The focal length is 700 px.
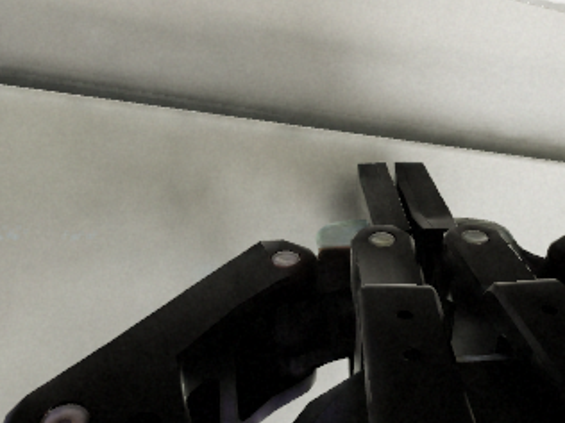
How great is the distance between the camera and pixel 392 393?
3.30 inches

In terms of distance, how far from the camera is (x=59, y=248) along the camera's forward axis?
0.478ft

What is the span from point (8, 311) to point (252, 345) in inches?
1.89

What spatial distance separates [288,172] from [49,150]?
0.181 ft

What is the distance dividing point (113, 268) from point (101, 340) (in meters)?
0.015

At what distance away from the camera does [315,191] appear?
0.172 m

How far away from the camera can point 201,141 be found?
0.545 ft

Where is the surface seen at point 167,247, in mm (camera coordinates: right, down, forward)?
(-25, 8, 154)

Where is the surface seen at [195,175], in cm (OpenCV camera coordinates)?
(-2.0, -0.8, 16.2)

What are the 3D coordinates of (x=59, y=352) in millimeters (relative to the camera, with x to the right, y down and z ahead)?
(-43, 27, 138)

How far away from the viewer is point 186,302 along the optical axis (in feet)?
0.360

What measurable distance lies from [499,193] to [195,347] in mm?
121

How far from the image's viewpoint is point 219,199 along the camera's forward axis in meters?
0.162

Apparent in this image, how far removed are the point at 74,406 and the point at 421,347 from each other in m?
0.045

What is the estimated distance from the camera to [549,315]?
98 mm

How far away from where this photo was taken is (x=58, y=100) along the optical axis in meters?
0.157

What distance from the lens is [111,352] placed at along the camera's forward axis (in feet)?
0.325
